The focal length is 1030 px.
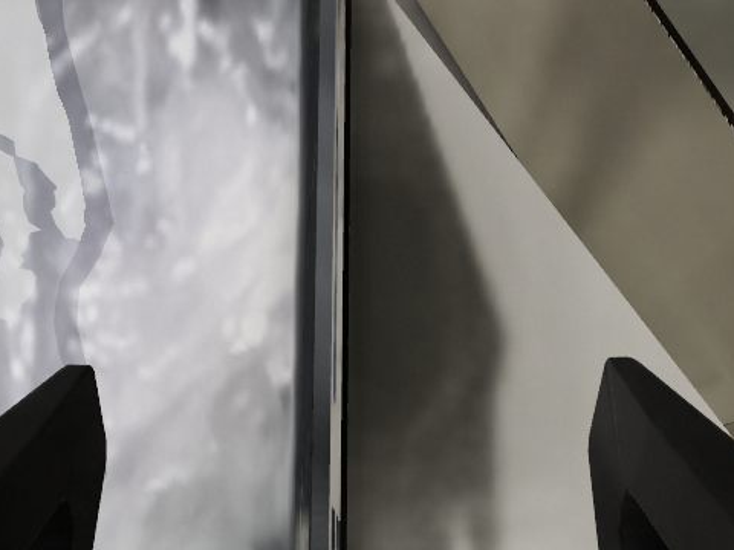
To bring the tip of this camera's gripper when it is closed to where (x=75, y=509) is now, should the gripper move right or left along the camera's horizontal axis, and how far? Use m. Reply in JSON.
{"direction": "left", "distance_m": 0.028}

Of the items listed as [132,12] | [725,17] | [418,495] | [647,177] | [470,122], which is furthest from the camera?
[647,177]

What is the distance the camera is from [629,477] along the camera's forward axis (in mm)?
101

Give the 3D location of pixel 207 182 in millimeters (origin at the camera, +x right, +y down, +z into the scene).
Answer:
(-36, -21, 230)

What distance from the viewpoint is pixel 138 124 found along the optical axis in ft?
0.755

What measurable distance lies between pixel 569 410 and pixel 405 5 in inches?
43.82

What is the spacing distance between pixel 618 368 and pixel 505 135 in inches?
47.68

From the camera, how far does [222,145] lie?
9.19 inches

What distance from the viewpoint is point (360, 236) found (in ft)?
1.092

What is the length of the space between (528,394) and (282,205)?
124mm

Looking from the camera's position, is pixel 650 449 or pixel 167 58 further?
pixel 167 58

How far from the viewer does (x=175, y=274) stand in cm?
22.5

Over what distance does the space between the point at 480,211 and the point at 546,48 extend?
748 mm

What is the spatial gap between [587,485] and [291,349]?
12.8 centimetres

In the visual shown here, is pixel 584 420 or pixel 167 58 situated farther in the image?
pixel 584 420

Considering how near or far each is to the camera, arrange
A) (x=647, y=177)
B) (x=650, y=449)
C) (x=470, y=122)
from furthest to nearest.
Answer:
(x=647, y=177) → (x=470, y=122) → (x=650, y=449)

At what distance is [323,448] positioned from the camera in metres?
0.146

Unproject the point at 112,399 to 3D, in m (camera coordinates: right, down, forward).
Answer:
(-0.054, 0.027, 0.221)

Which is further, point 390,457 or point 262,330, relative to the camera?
point 390,457

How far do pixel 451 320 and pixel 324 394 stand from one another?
18.1cm

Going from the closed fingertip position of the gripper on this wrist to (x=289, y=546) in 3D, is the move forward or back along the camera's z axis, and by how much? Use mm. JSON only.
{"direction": "forward", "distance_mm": 102}

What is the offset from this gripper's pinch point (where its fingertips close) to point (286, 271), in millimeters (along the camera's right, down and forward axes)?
(-16, -15, 114)

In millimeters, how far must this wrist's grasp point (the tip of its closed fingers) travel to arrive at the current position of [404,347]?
208

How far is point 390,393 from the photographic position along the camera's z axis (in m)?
0.320

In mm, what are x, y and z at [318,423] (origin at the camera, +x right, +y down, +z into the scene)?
(-7, 21, 147)

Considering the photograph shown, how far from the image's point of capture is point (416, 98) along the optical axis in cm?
34.6

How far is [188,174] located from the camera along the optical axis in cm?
22.9
